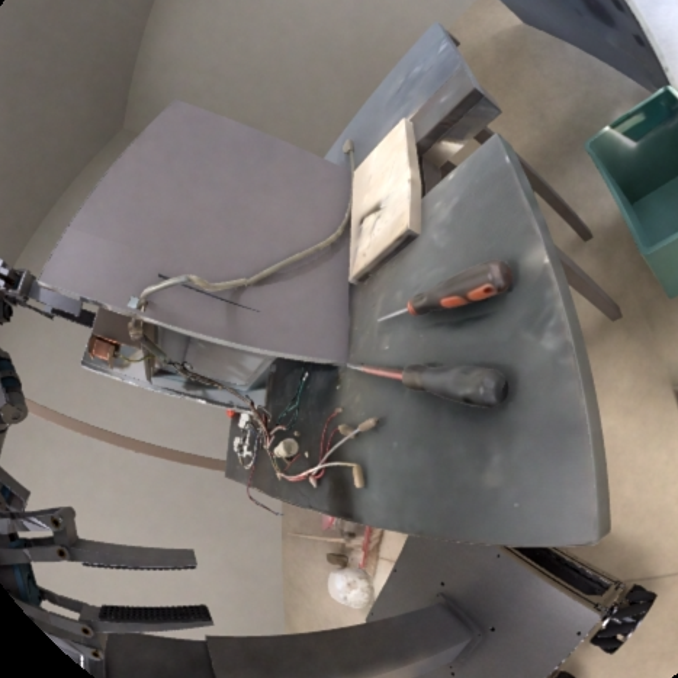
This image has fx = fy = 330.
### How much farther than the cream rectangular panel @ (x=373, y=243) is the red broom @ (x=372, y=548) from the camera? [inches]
40

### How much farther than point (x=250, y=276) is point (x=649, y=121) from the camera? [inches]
3

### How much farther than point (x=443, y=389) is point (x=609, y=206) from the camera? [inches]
21

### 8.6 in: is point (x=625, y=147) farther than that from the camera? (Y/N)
Y

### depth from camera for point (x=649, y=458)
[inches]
20

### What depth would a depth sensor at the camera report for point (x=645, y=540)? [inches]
18

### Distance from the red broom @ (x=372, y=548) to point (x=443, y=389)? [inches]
59

